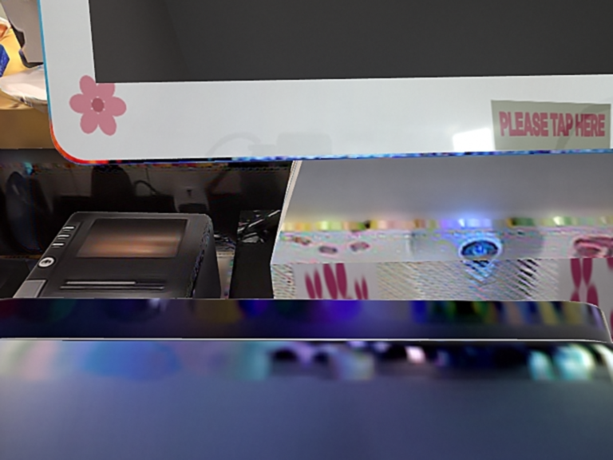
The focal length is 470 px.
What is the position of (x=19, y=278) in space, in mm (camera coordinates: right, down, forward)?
(-312, 52, 507)

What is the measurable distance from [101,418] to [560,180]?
251 millimetres

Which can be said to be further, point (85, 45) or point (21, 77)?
point (21, 77)

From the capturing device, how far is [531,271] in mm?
234

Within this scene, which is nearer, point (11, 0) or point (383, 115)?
point (383, 115)

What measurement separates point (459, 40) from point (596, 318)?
0.144m

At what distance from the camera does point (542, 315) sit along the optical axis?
0.173ft

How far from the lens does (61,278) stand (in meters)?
0.383

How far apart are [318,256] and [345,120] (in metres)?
0.073

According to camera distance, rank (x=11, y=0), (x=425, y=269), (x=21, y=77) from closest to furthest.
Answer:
(x=425, y=269), (x=11, y=0), (x=21, y=77)

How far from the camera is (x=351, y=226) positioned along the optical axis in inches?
9.00

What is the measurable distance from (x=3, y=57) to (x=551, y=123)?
537 millimetres

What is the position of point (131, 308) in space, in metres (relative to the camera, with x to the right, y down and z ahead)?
(-0.019, 0.009, 0.051)

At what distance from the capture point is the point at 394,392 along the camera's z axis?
0.146 ft

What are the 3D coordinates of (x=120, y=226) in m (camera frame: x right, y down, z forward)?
(-0.175, -0.003, 0.439)

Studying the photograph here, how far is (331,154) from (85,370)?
0.464ft

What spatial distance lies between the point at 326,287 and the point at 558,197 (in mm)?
127

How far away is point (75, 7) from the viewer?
0.542 feet

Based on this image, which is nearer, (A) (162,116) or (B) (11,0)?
(A) (162,116)

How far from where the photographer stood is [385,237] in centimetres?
22.7

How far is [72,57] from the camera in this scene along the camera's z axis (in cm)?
16.8

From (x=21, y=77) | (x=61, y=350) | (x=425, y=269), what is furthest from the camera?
(x=21, y=77)

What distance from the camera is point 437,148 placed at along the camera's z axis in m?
0.177
